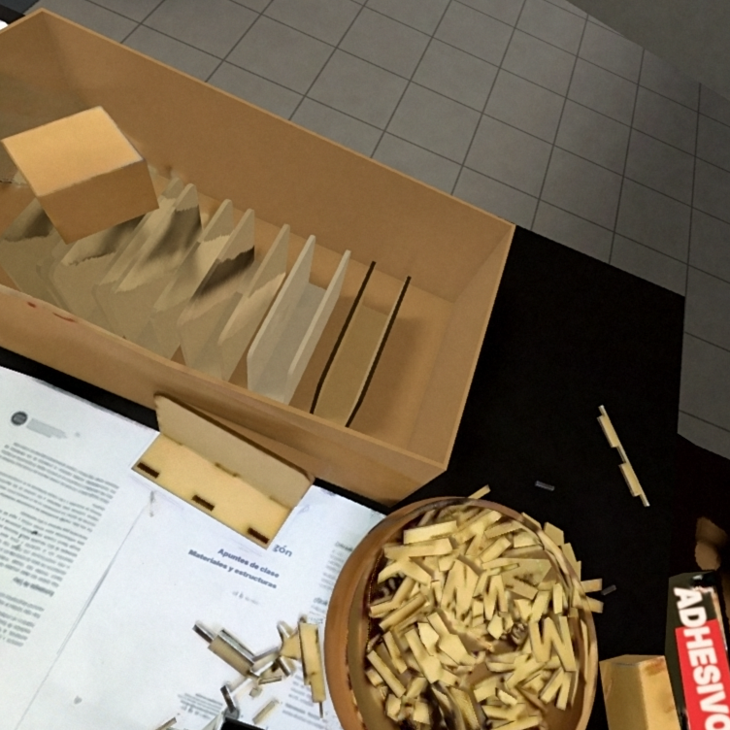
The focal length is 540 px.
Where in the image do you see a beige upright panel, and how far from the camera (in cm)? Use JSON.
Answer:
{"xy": [212, 314], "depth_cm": 37.8}

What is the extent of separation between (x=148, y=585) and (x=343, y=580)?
114 mm

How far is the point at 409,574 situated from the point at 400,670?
5.0 centimetres

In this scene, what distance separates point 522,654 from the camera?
0.340m

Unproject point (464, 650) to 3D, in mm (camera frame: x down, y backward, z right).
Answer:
(169, -327, 60)

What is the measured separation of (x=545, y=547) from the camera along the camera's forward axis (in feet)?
1.145

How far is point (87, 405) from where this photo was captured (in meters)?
0.368

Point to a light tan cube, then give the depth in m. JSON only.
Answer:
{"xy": [71, 176], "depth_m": 0.301}

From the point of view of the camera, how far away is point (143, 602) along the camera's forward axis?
13.06 inches

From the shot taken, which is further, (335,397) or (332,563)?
(335,397)

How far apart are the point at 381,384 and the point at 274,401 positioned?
145 mm

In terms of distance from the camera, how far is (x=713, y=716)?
41.3 centimetres

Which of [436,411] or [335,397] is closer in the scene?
[436,411]

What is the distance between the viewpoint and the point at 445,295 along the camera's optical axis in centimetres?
44.2

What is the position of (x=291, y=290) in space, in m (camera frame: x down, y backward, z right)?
(-0.050, -0.368, -0.048)

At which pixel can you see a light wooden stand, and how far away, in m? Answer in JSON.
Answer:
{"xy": [244, 482], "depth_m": 0.363}

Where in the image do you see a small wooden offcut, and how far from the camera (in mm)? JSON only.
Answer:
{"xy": [414, 572], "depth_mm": 332}

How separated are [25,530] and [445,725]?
265 millimetres

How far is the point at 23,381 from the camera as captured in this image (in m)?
0.367

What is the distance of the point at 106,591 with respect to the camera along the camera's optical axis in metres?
0.331

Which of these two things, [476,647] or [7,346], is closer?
[476,647]
